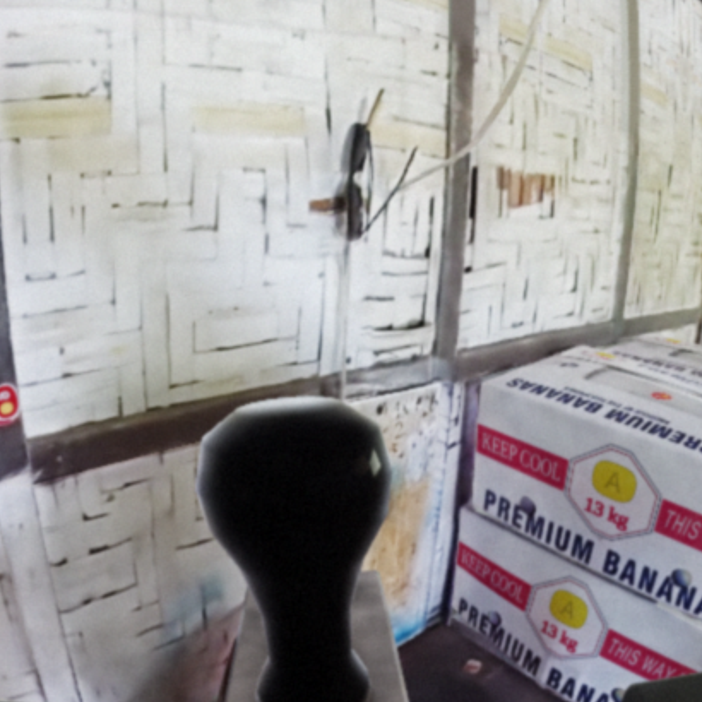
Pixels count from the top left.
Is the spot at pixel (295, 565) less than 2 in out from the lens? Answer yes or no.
No.
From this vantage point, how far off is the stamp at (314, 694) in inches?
4.2 in, roughly.
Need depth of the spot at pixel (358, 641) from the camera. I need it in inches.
I'd say 5.5 in.
